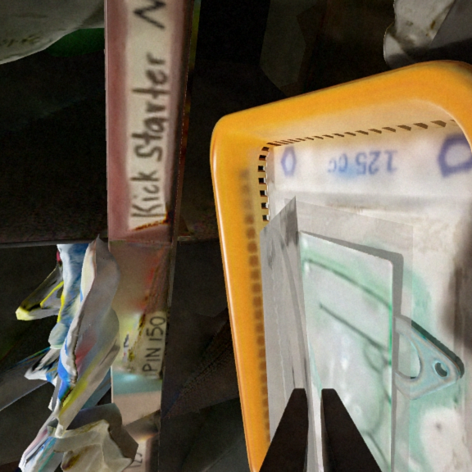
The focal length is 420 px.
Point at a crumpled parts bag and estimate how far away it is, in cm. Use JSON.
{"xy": [81, 372], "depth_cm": 24.4}
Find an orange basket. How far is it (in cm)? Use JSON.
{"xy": [405, 94], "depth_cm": 12.8}
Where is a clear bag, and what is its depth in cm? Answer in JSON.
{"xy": [294, 346], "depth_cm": 13.7}
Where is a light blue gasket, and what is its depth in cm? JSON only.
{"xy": [432, 382], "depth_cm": 17.7}
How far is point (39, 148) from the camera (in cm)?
32.1
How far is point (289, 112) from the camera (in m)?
0.178
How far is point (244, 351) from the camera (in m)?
0.281
